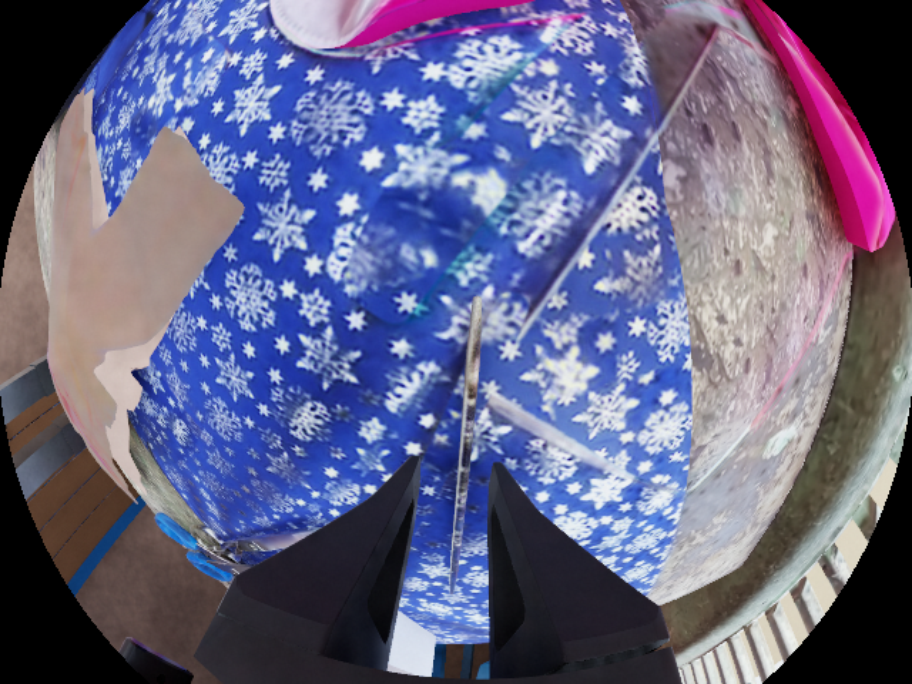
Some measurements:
**Question:** Work out how far left or right the flat beige material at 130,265 is from the claw. (Unit: meters)
**Answer:** left: 0.159m

**Question:** Give me the depth of the flat beige material. (Unit: meters)
**Answer:** 0.092m

**Question:** What translation, sideways and vertical only, points the jaws at the thin metal rod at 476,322, in meters?
**Answer:** right: 0.006m, up: 0.052m

**Question:** How big is the sideways gap from the hand to the surface at 479,351, and which way, in meters?
**Answer:** right: 0.007m

**Question:** Report the horizontal and vertical correction that brings the gripper in line with the surface at 116,281. (Unit: meters)
**Answer:** left: 0.171m, up: 0.076m

**Question:** Operator check: the surface at 341,40 left or right of TCP?
**Answer:** left

**Question:** The flat beige material: does the gripper go up or down in its camera picture to point straight at it?
**Answer:** up

